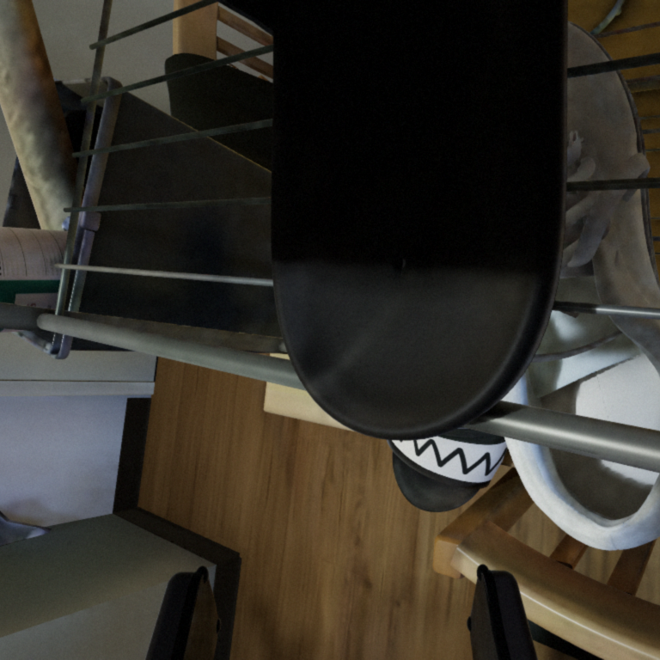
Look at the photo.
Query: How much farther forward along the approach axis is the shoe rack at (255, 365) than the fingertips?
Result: 96 millimetres
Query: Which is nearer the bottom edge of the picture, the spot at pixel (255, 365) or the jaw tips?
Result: the jaw tips
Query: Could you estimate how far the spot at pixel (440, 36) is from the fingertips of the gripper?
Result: 138 millimetres
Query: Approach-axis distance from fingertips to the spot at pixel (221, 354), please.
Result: 108 millimetres
